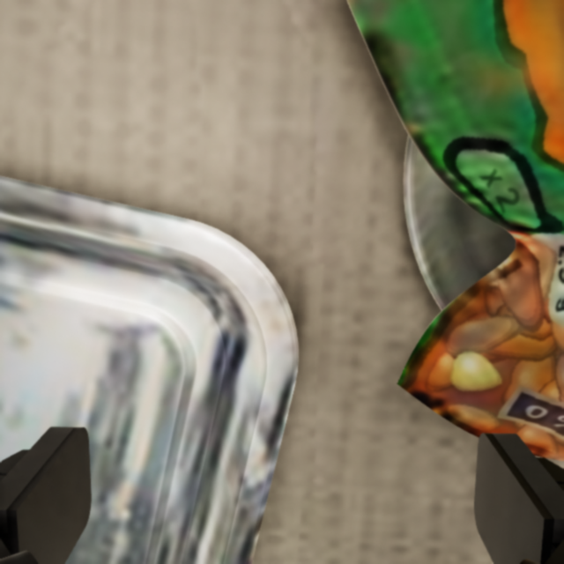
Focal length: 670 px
Depth reading at the spot at pixel [428, 394]? In inches, please. Roughly is fine.
7

From this vantage point, how far off is the spot at pixel [227, 403]? In inches, please. Roughly is fine.
9

Is the spot at pixel [463, 25] nearer the camera than the spot at pixel [228, 264], or is it the reverse?
spot at pixel [463, 25]

How far away does the spot at pixel [27, 235] sit from the point where this was shot? In inches, please. Roughly is fine.
8

From the camera, how far is the spot at pixel [218, 444]? In inches, please. Roughly is fine.
9

